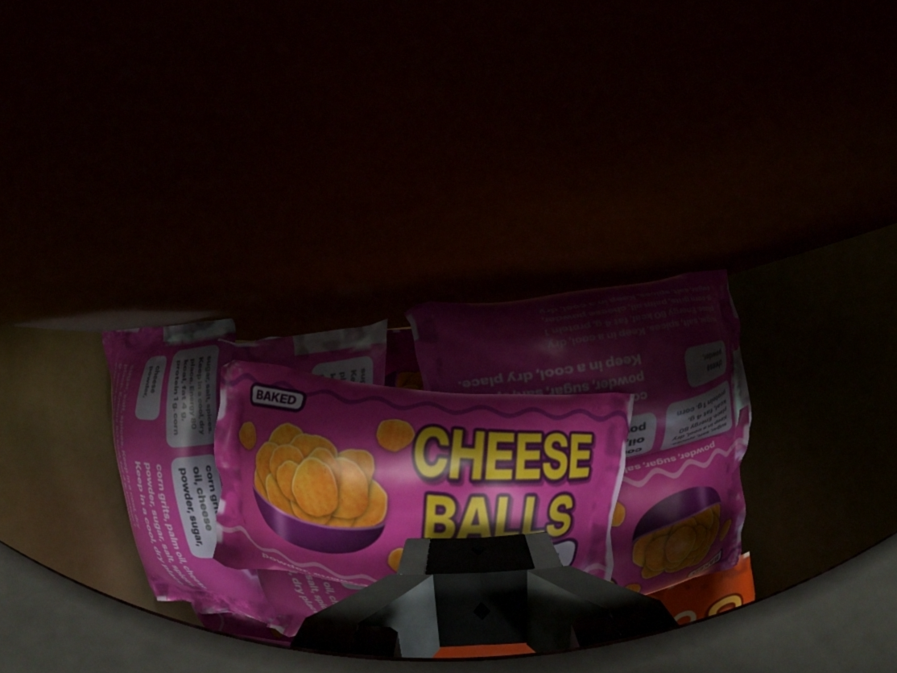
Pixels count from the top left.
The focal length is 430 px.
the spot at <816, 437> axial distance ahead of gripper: 3.7 centimeters
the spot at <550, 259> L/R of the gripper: right
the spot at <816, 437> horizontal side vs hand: right
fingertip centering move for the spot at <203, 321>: left: 10.8 centimeters and up: 5.2 centimeters
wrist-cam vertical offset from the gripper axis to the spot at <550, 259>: up: 6.7 centimeters
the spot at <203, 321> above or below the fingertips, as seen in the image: above
